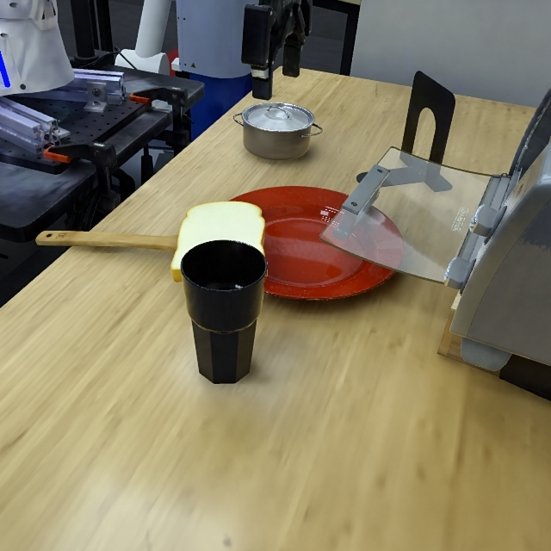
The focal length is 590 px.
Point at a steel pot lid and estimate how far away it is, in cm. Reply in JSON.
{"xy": [258, 114], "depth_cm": 97.9}
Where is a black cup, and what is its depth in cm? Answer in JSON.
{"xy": [211, 294], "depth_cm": 49.8}
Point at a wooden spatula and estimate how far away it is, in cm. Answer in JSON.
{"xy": [108, 237], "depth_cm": 74.4}
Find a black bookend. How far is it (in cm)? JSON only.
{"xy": [444, 108], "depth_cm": 85.2}
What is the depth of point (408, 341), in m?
0.646
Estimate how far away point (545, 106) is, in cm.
74.4
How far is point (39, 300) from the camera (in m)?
0.670
